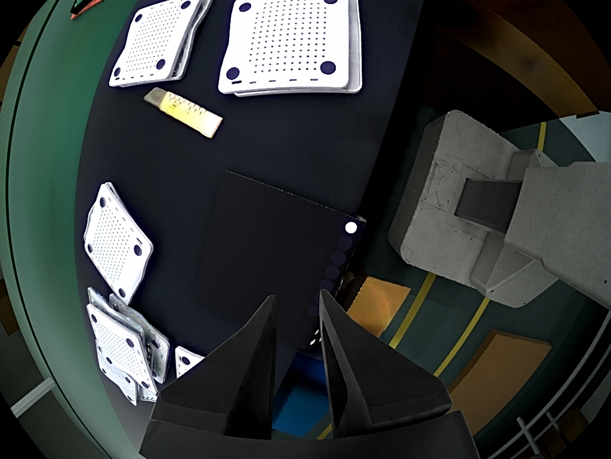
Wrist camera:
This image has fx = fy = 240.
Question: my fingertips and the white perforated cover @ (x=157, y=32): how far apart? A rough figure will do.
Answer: Roughly 11 in.

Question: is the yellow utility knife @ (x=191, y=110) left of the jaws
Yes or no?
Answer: Yes.

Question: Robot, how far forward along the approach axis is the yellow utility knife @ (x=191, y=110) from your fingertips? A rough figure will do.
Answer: About 5 in, forward only.

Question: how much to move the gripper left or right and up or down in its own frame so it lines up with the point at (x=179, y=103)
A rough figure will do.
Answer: Move the gripper 4 in left and 4 in up.

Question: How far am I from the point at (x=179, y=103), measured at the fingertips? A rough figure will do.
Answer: 8 in from the fingertips.

